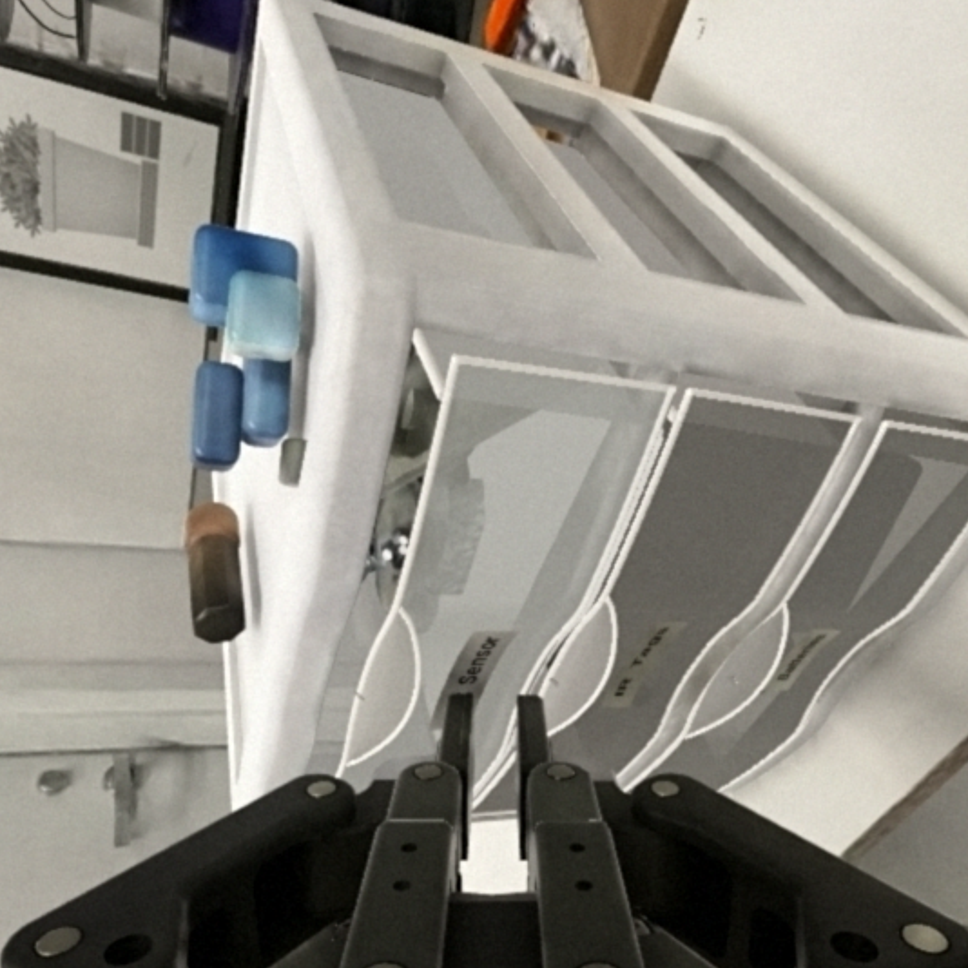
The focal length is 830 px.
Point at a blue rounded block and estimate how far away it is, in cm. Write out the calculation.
Location: (245, 289)
Endpoints: (246, 232), (249, 445)
Apparent size = √((249 - 246)² + (445 - 232)²) = 213 px
Actual size ≈ 4.4 cm
Depth = focal length × actual size / apparent size = 830 × 4.4 / 213 = 17.1 cm
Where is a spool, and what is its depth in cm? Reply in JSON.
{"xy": [214, 11], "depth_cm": 77.0}
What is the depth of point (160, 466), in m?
1.40
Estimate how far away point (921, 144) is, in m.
0.24
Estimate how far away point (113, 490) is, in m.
1.40
